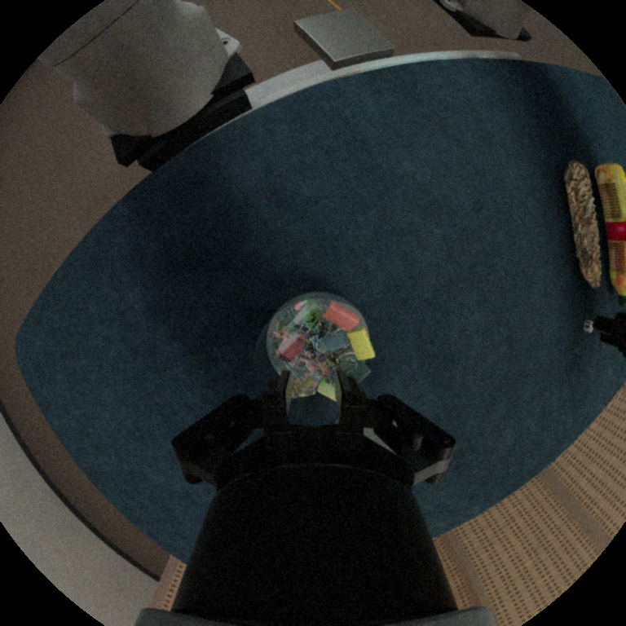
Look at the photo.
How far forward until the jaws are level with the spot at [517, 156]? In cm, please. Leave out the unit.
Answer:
5.8
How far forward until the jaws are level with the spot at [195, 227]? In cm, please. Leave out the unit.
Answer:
5.8
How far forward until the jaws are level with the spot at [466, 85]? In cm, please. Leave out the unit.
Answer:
5.8
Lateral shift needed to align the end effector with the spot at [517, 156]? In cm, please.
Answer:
24.4 right
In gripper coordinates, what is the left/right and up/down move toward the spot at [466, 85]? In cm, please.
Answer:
18.4 right; 32.1 up
